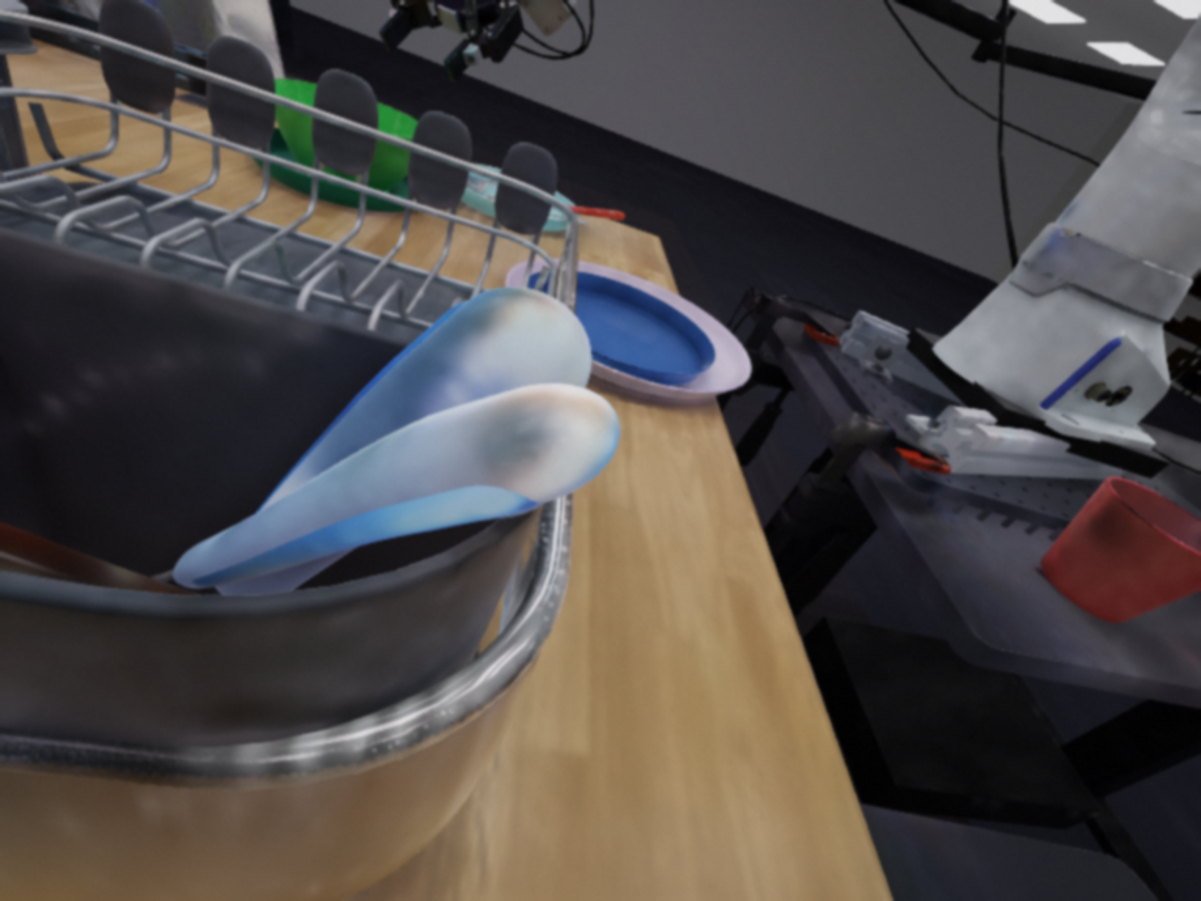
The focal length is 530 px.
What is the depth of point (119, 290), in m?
0.087
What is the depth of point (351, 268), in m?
0.399
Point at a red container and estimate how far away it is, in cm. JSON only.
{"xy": [1117, 567], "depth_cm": 36.0}
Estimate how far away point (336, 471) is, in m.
0.074
